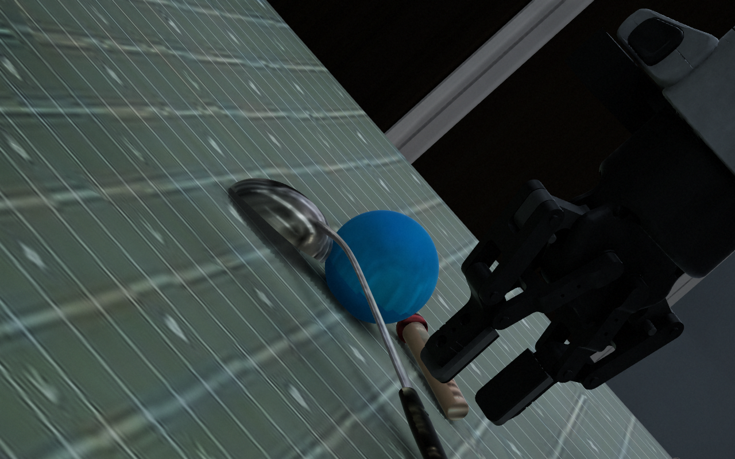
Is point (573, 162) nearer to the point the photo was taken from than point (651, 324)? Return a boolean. false
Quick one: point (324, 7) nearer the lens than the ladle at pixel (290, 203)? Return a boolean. false
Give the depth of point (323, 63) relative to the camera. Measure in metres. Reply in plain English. Close to 2.51 m.
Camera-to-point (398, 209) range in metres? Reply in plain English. Its depth is about 1.81 m.
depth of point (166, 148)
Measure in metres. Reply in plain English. Roughly 1.25 m from the viewpoint.
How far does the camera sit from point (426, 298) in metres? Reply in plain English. Close to 1.33 m.
